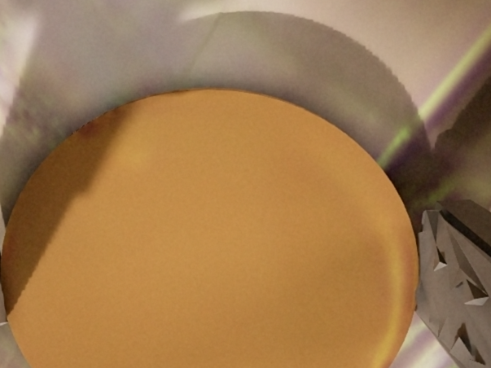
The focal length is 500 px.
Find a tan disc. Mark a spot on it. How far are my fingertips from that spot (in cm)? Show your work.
Where the fingertips would meet: at (204, 266), depth ≈ 7.1 cm
Tan disc: at (162, 312), depth ≈ 7.1 cm
Forward = object depth − fingertip depth = 7.1 − 7.1 = 0.0 cm
Right of the fingertips ≈ -0.6 cm
Down from the fingertips ≈ 0.6 cm
Distance = √(forward² + right² + down²) = √(0.0² + (-0.6)² + 0.6²) = 0.8 cm
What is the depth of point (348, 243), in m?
0.066
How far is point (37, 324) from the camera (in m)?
0.072
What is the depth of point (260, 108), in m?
0.059
